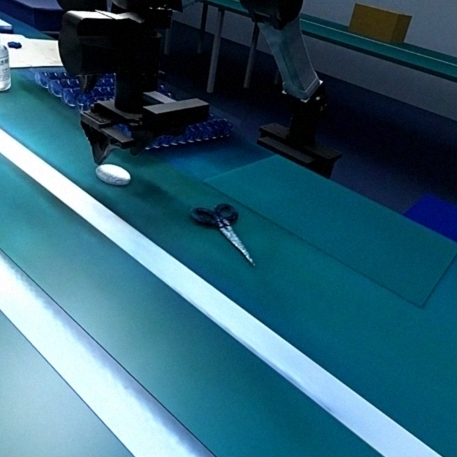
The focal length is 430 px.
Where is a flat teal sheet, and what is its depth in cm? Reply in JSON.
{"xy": [357, 226], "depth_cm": 70.5}
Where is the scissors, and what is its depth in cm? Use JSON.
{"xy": [216, 213], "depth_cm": 64.3}
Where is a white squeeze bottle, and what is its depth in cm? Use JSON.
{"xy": [0, 77], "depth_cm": 88.6}
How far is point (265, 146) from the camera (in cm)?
96.9
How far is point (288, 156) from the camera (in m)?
0.936
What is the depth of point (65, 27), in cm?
49.2
